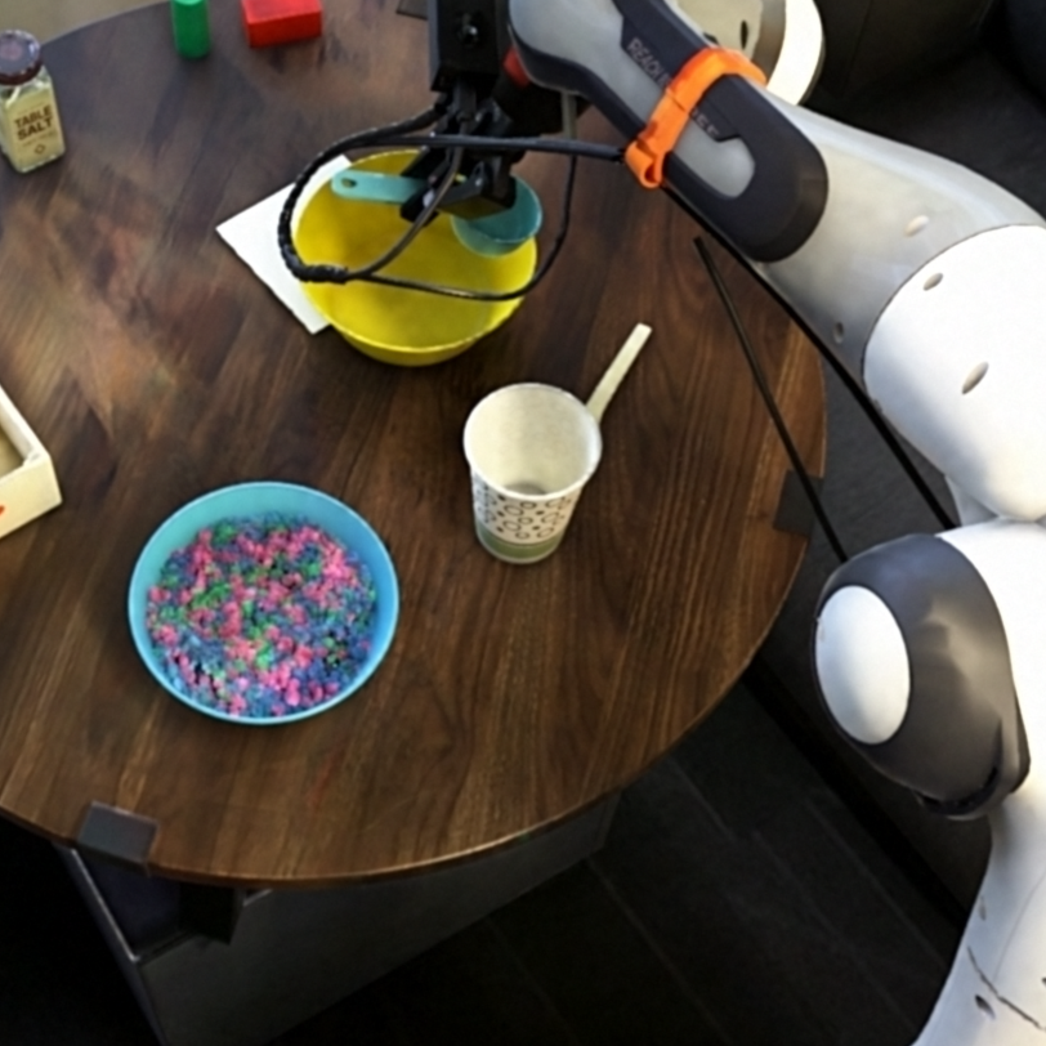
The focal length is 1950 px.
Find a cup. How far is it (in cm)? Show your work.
Position in the image: (526, 494)
Edges: (465, 442), (578, 497)
Apparent size = sqrt((578 - 465)**2 + (497 - 442)**2) = 126 px
Physical size ~ 8.4 cm
Distance = focal length * physical size / apparent size = 1950 * 8.4 / 126 = 130.0 cm
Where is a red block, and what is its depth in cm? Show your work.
Position in the image: (275, 16)
Edges: (243, 23), (321, 9)
Apparent size = sqrt((321 - 243)**2 + (23 - 9)**2) = 79 px
Physical size ~ 6.5 cm
Distance = focal length * physical size / apparent size = 1950 * 6.5 / 79 = 160.4 cm
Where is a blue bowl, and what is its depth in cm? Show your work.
Position in the image: (197, 514)
Edges: (129, 603), (397, 603)
Apparent size = 397 - 129 = 268 px
Physical size ~ 17.5 cm
Distance = focal length * physical size / apparent size = 1950 * 17.5 / 268 = 127.3 cm
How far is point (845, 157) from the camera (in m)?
0.89
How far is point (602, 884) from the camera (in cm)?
232.1
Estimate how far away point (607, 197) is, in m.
1.49
